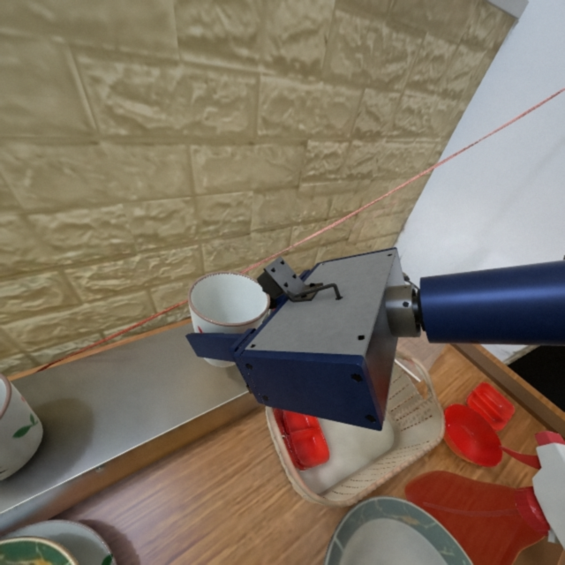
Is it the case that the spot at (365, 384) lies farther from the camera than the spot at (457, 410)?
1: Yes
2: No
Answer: 2
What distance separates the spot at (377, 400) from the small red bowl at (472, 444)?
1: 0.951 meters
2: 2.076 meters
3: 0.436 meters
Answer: 3
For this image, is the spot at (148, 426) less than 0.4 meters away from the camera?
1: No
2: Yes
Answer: 2
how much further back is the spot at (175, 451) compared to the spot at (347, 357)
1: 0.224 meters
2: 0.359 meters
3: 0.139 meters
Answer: 1
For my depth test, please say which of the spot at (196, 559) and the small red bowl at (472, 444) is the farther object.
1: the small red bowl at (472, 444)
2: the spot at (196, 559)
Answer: 1
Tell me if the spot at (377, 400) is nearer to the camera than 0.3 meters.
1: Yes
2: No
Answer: 1
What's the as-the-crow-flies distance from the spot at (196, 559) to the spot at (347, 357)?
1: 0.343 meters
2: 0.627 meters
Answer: 1
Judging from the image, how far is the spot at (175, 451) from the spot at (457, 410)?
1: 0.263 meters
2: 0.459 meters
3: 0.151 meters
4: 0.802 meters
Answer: 2
